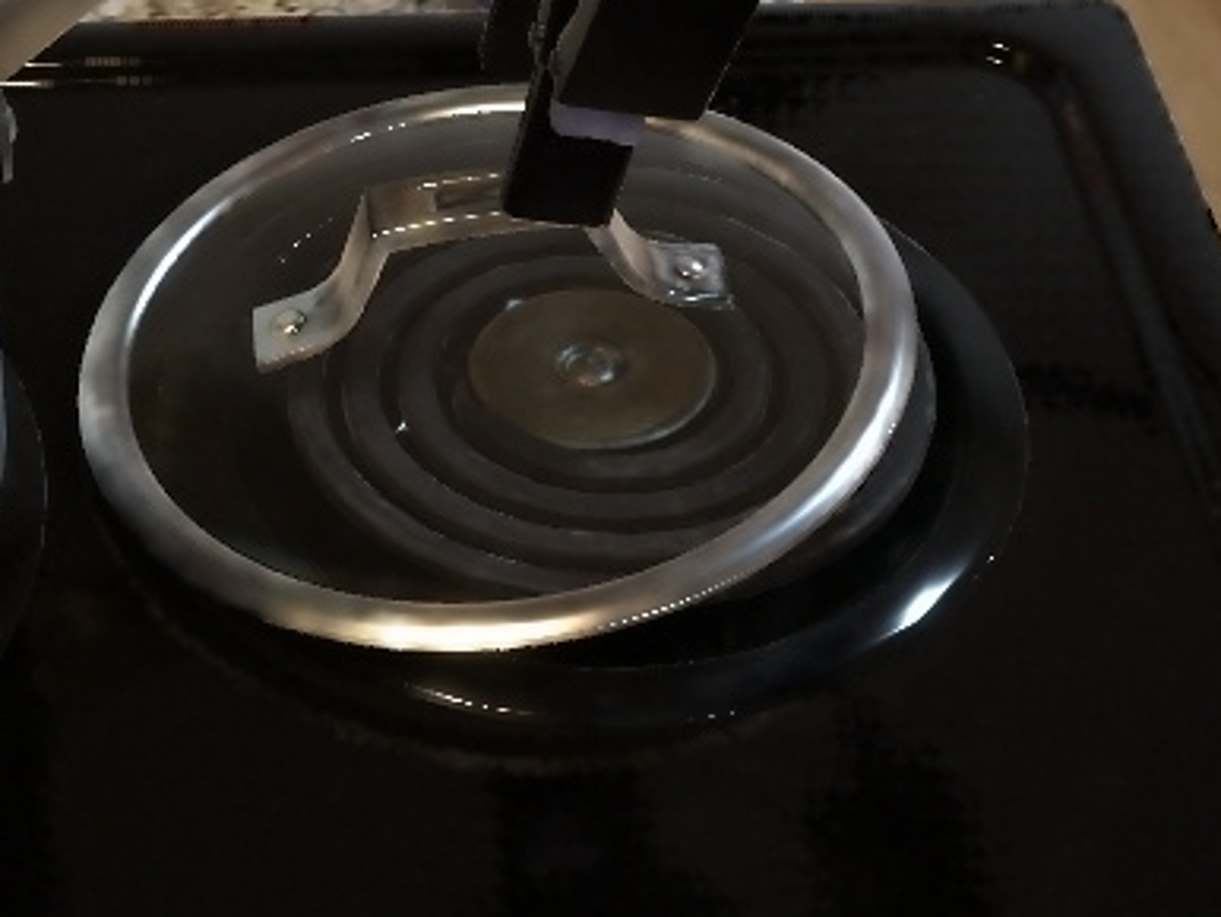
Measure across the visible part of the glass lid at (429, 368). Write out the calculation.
Real size ≈ 17.6 cm
Edge pixels: (83, 368), (913, 368)
Apparent size = 913 − 83 = 830 px
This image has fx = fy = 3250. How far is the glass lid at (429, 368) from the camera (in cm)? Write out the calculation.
Distance = focal length × real size / apparent size = 3250 × 17.6 / 830 = 68.9 cm
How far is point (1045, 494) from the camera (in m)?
0.685
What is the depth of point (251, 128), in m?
0.780
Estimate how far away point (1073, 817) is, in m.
0.615
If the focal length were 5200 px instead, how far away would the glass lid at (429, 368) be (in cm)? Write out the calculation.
Distance = focal length × real size / apparent size = 5200 × 17.6 / 830 = 110.3 cm
